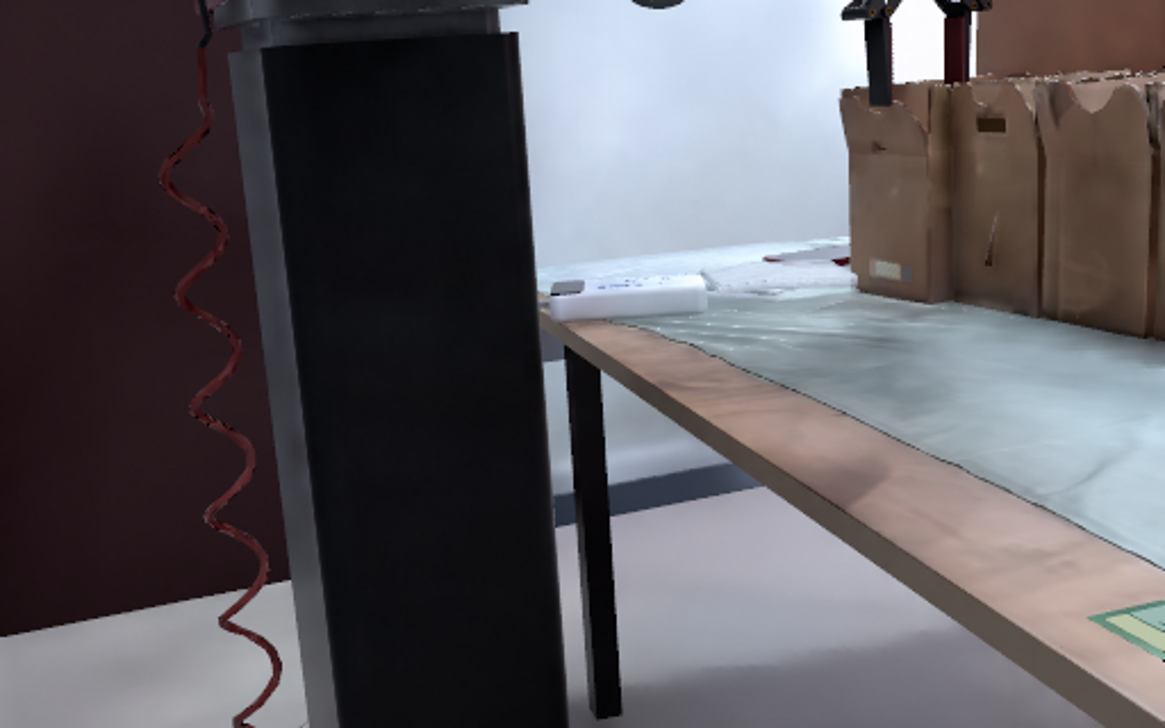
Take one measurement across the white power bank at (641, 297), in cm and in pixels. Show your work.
Real span ≈ 14.6 cm
Edges: (550, 302), (707, 294)
Span in the image = sqrt((707 - 550)^2 + (302 - 294)^2) = 157 px
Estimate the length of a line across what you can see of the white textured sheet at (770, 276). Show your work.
Real span ≈ 13.4 cm
Edges: (708, 280), (850, 271)
Span in the image = sqrt((850 - 708)^2 + (280 - 271)^2) = 142 px
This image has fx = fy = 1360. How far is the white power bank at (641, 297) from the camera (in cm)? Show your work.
Depth = focal length * real span / span in the image = 1360 * 14.6 / 157 = 126.5 cm
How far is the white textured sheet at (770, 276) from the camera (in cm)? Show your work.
Depth = focal length * real span / span in the image = 1360 * 13.4 / 142 = 128.3 cm
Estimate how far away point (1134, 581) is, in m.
0.607
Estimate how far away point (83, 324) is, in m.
1.913
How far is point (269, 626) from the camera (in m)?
1.933
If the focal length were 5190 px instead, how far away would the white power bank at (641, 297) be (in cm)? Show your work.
Depth = focal length * real span / span in the image = 5190 * 14.6 / 157 = 482.6 cm
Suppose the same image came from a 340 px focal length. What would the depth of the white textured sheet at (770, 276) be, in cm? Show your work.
Depth = focal length * real span / span in the image = 340 * 13.4 / 142 = 32.1 cm
